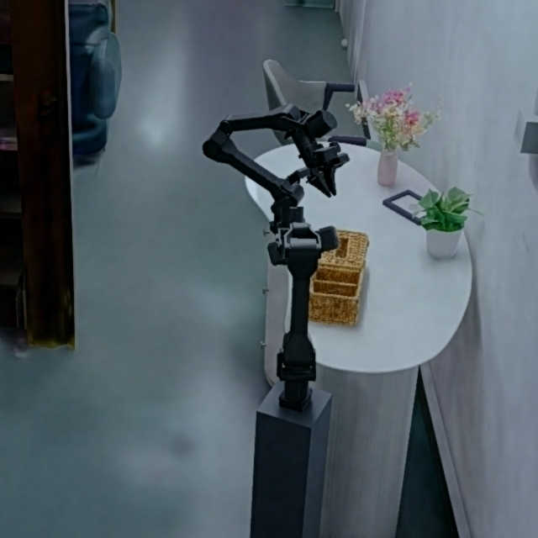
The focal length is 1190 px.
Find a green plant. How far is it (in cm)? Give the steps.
Pixel: (440, 212)
Endpoints: (426, 241), (463, 191)
Apparent size = √((463 - 426)² + (241 - 191)²) = 62 px
Real size ≈ 17.8 cm
Depth = focal length · real size / apparent size = 1190 · 17.8 / 62 = 341.6 cm
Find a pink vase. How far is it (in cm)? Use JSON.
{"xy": [391, 161], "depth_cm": 369.2}
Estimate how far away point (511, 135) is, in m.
3.036
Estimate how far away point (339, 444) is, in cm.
319.8
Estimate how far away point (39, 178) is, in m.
3.853
